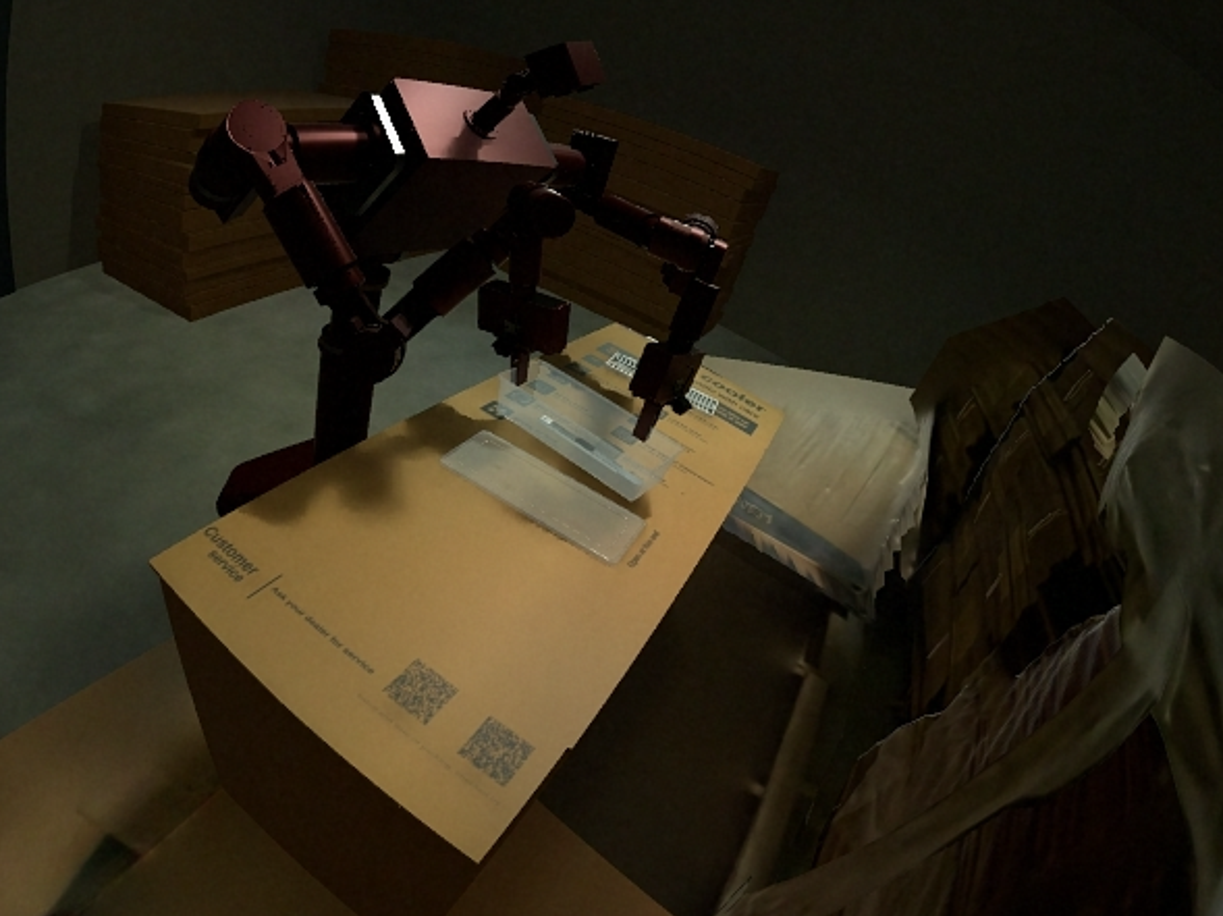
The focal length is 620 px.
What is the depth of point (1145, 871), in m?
0.26
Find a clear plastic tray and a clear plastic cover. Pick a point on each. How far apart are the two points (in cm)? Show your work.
Clear plastic tray: at (557, 416), depth ≈ 88.7 cm
Clear plastic cover: at (584, 512), depth ≈ 87.2 cm
Offset in the image plane ≈ 14.3 cm
Depth offset = 88.7 − 87.2 = 1.5 cm
Straight-line distance = √(offset in the image plane² + depth offset²) = √(14.3² + 1.5²) = 14.4 cm
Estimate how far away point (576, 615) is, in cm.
72.8
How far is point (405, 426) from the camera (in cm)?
92.0
